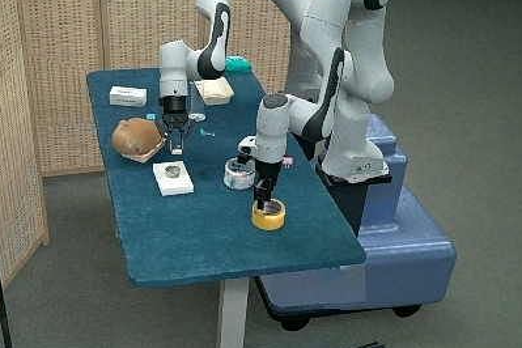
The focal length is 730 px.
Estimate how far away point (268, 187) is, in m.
2.107
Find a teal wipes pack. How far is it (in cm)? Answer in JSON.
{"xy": [232, 66], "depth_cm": 306.4}
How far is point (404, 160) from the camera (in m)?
2.683
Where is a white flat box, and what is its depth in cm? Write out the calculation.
Location: (187, 186)
Edge pixels: (157, 180), (188, 176)
Apparent size = √((188 − 157)² + (180 − 176)²) = 31 px
Physical size ≈ 10.2 cm
Distance from the camera = focal length × physical size ÷ apparent size = 730 × 10.2 ÷ 31 = 240.2 cm
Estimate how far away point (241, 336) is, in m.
2.406
